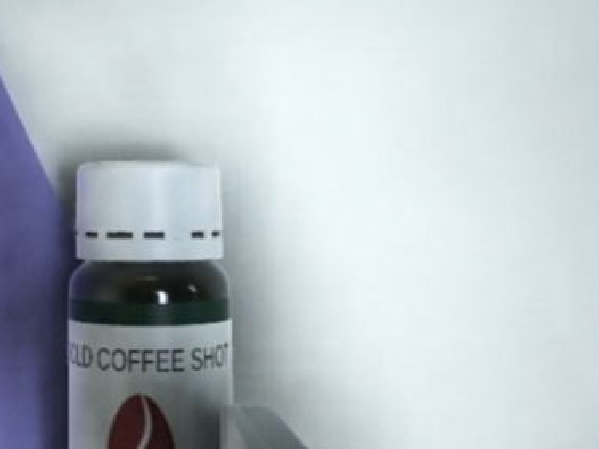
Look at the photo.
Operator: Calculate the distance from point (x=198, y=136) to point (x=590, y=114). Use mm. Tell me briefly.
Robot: Point (x=590, y=114) lies at a distance from point (x=198, y=136) of about 62 millimetres.
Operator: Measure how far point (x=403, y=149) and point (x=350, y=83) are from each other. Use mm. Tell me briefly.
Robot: Measured in 3D, the distance from point (x=403, y=149) to point (x=350, y=83) is 13 millimetres.
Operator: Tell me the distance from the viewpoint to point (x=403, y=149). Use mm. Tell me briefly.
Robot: Point (x=403, y=149) has a depth from the camera of 170 millimetres.
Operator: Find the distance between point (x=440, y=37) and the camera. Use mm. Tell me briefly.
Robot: Looking through the camera, point (x=440, y=37) is about 170 millimetres away.
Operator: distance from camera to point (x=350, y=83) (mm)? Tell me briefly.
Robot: The range from the camera to point (x=350, y=83) is 168 millimetres.
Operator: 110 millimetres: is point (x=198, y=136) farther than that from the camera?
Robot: Yes.
